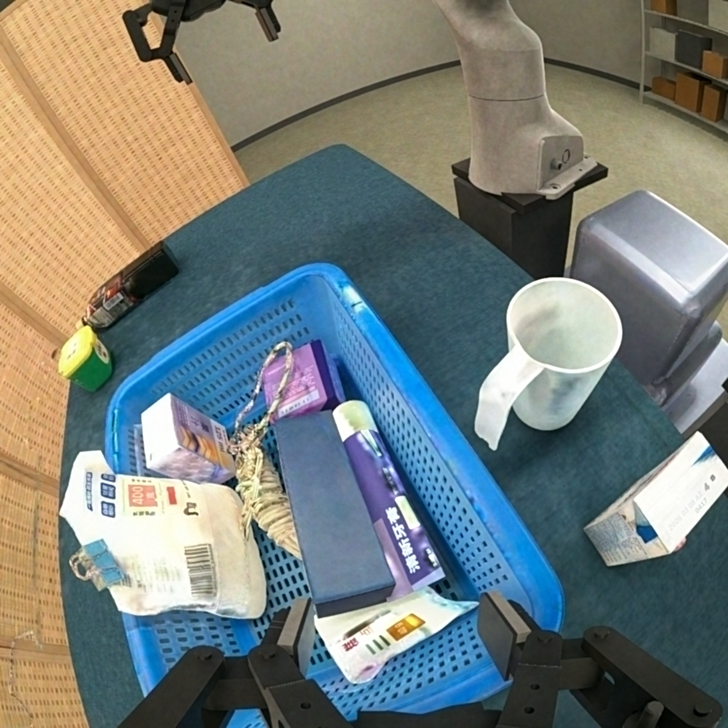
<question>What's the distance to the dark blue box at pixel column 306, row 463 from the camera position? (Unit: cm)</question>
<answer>That's 26.4cm.</answer>
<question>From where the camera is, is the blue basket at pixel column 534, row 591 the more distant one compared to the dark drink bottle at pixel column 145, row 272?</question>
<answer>no</answer>
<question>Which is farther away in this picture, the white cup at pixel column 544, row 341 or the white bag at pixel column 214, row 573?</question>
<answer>My answer is the white cup.</answer>
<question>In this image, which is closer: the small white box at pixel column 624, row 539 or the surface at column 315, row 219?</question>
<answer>That would be the small white box at pixel column 624, row 539.</answer>
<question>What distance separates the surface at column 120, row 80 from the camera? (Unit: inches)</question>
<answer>The surface at column 120, row 80 sits about 30.9in away.</answer>
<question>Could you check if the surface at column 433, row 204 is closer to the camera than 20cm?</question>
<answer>no</answer>
